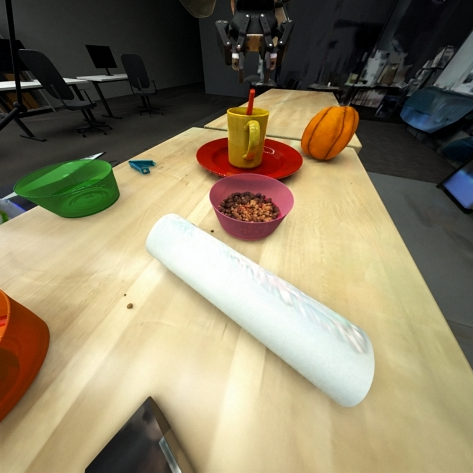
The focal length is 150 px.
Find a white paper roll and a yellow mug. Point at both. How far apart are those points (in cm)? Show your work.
White paper roll: at (298, 315), depth ≈ 10.3 cm
Yellow mug: at (251, 147), depth ≈ 27.8 cm
Difference across the image ≈ 22.5 cm
Depth difference = 27.8 − 10.3 = 17.5 cm
Distance = √(difference across the image² + depth difference²) = √(22.5² + 17.5²) = 28.5 cm
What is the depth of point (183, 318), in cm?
14.9
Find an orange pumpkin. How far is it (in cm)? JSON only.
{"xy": [336, 134], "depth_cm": 34.2}
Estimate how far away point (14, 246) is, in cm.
20.0
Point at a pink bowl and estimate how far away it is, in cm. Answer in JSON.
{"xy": [265, 182], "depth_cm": 24.9}
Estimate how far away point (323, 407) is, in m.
0.112
